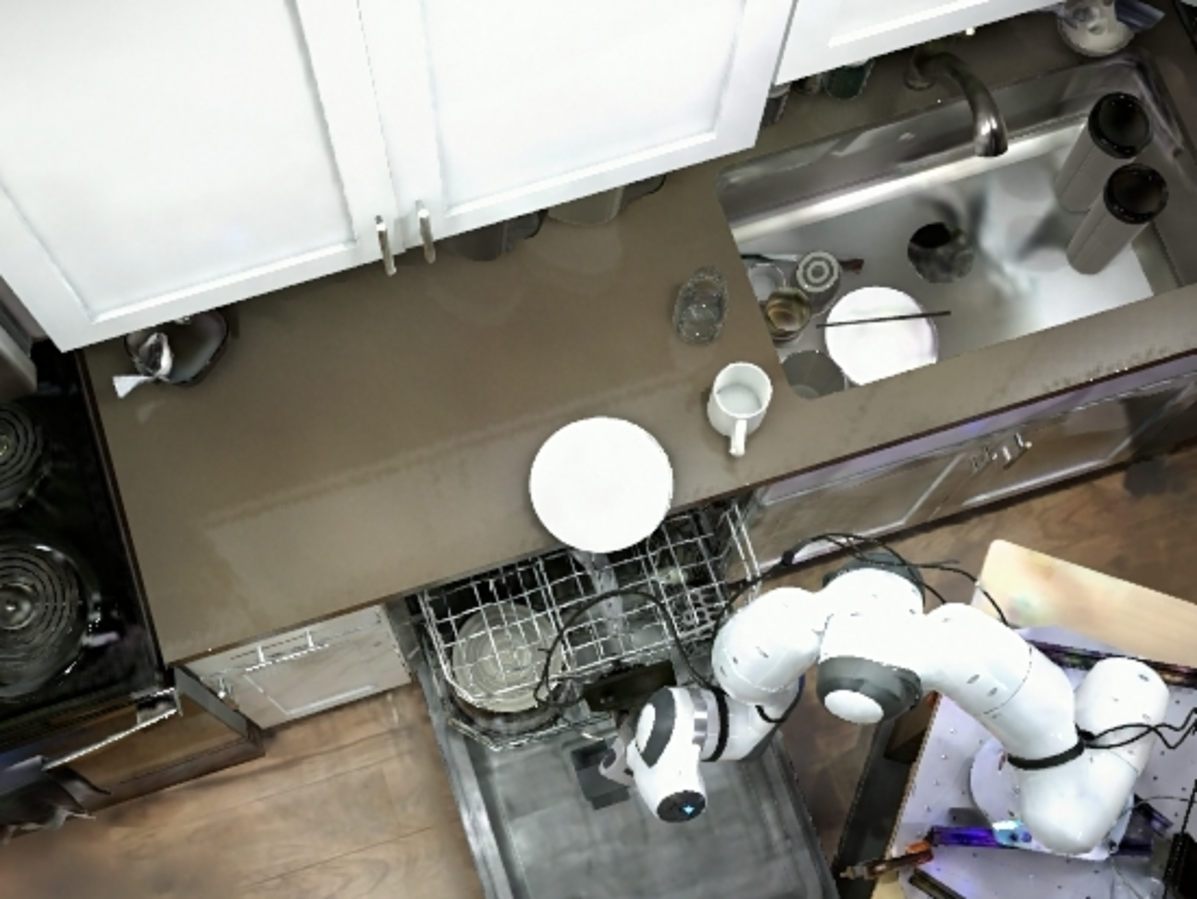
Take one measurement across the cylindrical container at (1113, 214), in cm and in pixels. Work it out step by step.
Real size ≈ 8.1 cm
Edge pixels: (1095, 200), (1133, 238)
Size in the image = √((1133 − 1095)² + (238 − 200)²) = 54 px
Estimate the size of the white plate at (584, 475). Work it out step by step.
Real size ≈ 20.1 cm
Edge pixels: (550, 436), (648, 534)
Size in the image = √((648 − 550)² + (534 − 436)²) = 139 px
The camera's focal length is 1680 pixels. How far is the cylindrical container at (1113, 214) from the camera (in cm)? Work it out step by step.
Distance = focal length × real size / size in the image = 1680 × 8.1 / 54 = 252.0 cm
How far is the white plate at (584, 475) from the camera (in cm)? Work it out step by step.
Distance = focal length × real size / size in the image = 1680 × 20.1 / 139 = 242.9 cm
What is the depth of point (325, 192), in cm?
187.4
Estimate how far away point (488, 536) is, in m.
2.430
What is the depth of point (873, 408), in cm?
246.7
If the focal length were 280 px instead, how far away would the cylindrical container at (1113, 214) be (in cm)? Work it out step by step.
Distance = focal length × real size / size in the image = 280 × 8.1 / 54 = 42.0 cm
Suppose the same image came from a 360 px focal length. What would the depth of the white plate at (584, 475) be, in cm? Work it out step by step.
Distance = focal length × real size / size in the image = 360 × 20.1 / 139 = 52.1 cm
